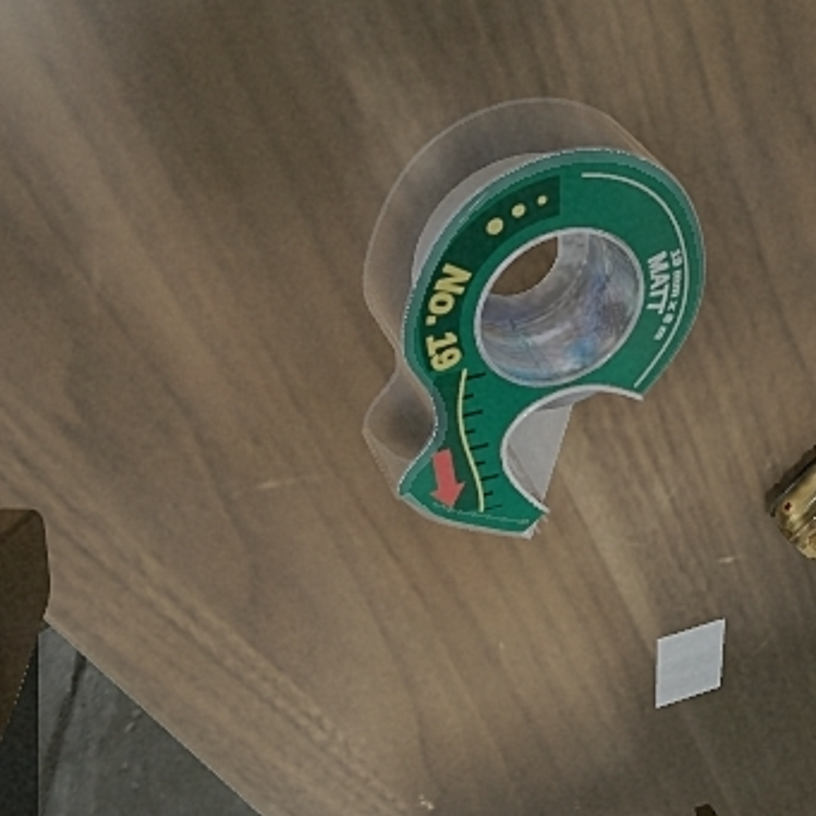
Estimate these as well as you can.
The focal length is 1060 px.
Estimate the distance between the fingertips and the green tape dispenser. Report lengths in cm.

About 7.6 cm.

